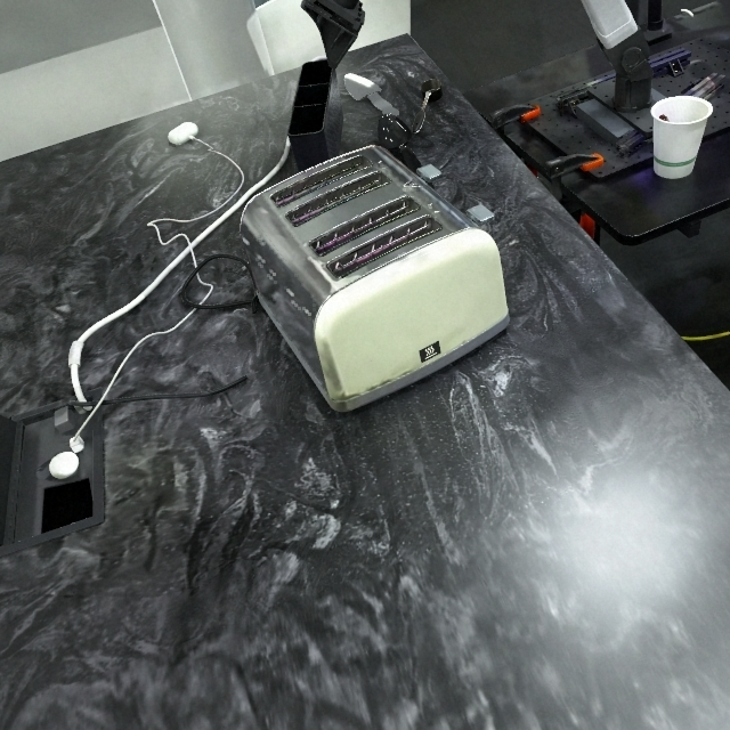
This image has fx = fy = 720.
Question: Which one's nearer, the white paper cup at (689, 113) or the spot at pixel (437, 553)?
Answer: spot at pixel (437, 553)

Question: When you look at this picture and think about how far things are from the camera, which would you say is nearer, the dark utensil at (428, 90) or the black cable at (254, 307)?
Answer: black cable

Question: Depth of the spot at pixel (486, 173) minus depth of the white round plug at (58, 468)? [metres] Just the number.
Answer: 0.264

